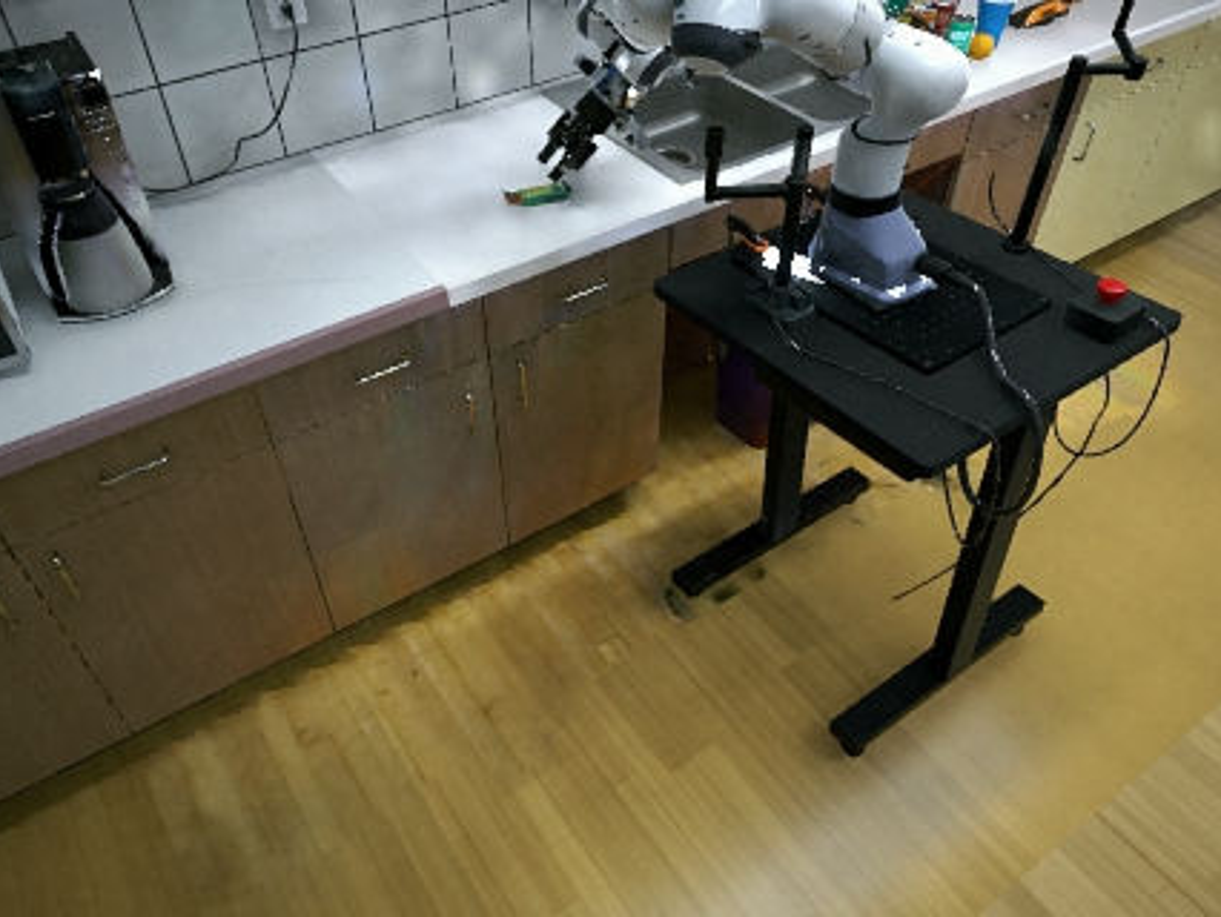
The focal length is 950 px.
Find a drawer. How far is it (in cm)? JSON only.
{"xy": [35, 491], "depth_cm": 146.3}
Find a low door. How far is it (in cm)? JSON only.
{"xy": [382, 531], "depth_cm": 195.2}
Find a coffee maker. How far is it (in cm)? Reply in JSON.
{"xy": [50, 98], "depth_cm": 140.2}
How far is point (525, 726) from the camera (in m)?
2.005
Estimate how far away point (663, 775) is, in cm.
192.2
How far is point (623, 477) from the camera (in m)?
2.322
